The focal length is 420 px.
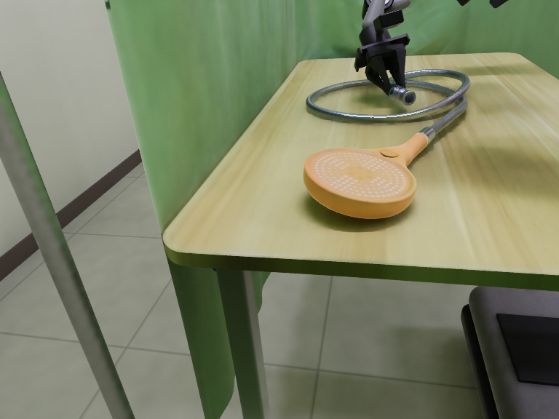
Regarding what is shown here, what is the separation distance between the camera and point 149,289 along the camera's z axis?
1.551 metres

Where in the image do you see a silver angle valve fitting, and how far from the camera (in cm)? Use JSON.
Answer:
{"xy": [410, 97], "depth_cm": 77.3}

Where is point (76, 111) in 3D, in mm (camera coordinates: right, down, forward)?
(-996, -481, 2067)

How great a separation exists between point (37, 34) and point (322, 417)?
1.874 metres

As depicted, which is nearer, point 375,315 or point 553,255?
point 553,255

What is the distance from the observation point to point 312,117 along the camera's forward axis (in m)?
0.802

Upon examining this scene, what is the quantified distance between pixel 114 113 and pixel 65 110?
39.8 cm

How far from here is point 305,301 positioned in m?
1.437

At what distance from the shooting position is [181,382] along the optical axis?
1186 millimetres

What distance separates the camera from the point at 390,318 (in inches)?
52.70

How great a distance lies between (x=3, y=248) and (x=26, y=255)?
4.54 inches

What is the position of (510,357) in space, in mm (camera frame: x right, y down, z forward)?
(510, 327, 929)

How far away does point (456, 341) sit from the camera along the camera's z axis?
1242 millimetres

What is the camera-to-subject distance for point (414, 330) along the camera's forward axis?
1289mm

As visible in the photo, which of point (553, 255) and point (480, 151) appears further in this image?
point (480, 151)

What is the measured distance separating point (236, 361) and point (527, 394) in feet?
2.099

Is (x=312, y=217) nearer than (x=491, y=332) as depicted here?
Yes

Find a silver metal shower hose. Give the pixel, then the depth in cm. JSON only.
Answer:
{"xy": [360, 118], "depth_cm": 74.4}

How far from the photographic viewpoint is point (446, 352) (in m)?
1.210
